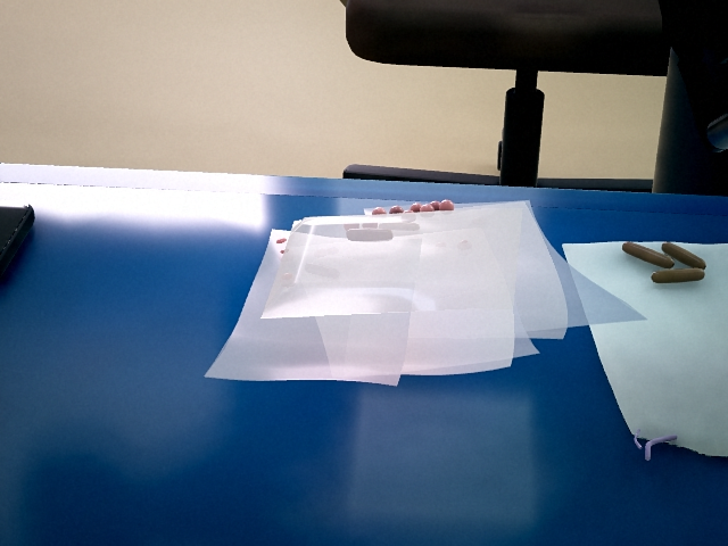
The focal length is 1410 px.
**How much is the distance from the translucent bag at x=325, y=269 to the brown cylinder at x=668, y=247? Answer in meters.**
0.144

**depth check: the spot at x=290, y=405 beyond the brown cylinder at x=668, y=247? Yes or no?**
No.

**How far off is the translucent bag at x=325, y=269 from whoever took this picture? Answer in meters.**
0.525

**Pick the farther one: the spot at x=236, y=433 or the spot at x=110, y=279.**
spot at x=110, y=279

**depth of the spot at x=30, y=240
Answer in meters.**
0.581

